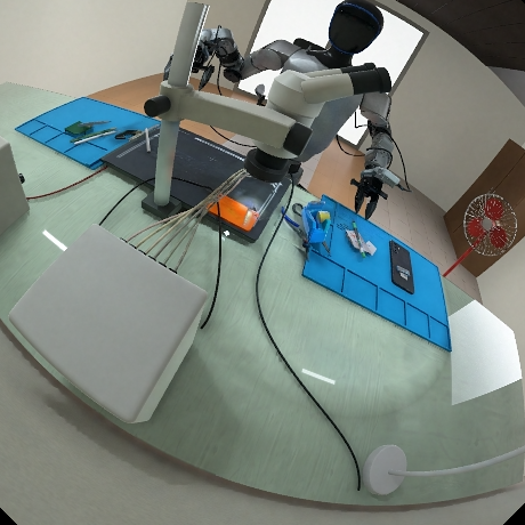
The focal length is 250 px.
Ignore everything else; how wide is the blue tape dispenser? Answer: 5.4 cm
The light grey box near (x=83, y=318) is how far from the camera? Answer: 15.7 cm
